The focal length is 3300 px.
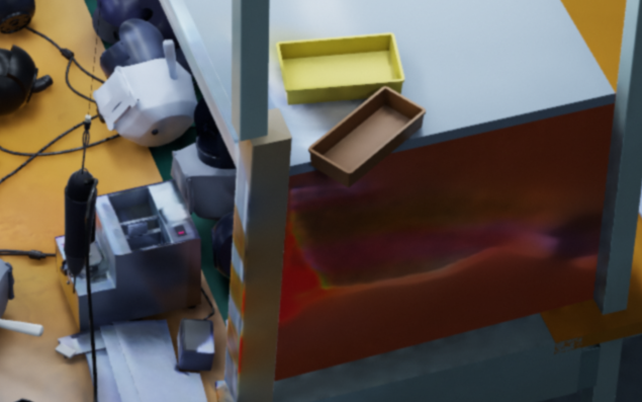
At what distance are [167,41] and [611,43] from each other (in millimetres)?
745

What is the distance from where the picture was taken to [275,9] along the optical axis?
450.5cm

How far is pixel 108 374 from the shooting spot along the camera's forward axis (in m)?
4.611

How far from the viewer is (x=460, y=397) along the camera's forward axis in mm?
4693

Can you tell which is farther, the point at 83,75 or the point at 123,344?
the point at 83,75

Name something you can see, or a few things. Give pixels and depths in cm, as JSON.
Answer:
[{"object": "yellow parts bin", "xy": [322, 68], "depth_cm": 441.7}]

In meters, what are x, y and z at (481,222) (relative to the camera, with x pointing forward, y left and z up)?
(4.540, -0.221, -0.029)

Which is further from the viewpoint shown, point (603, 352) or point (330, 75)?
point (603, 352)

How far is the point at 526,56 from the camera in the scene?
4.449 meters

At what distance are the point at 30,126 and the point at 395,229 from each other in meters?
0.738

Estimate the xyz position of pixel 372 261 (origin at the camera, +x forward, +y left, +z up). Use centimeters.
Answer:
(451.6, -7.0, -8.3)

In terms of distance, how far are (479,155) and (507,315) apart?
339 mm

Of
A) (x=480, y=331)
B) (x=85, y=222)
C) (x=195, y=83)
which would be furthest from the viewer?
(x=195, y=83)

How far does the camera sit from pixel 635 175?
4534 mm

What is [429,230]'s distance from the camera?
14.807ft

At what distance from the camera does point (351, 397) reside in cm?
461.2

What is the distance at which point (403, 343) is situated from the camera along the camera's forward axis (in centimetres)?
465.8

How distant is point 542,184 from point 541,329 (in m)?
0.263
